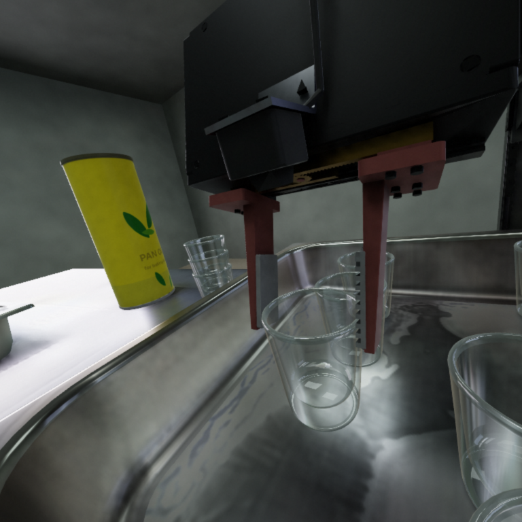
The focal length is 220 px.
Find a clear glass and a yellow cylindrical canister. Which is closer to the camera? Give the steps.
Clear glass: at (303, 349), depth ≈ 9.4 cm
Yellow cylindrical canister: at (123, 251), depth ≈ 35.1 cm
Comparison: 9.4 < 35.1
Answer: clear glass
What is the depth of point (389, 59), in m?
0.074
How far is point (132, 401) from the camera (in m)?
0.127
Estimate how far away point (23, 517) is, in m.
0.075
